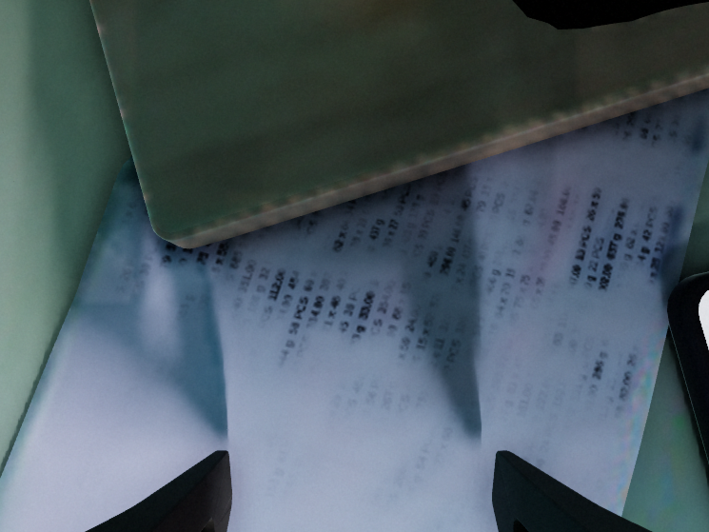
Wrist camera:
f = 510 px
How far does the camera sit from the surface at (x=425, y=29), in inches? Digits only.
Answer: 4.9
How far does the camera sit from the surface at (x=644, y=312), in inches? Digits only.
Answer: 5.2
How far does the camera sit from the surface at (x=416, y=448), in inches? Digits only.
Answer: 5.0
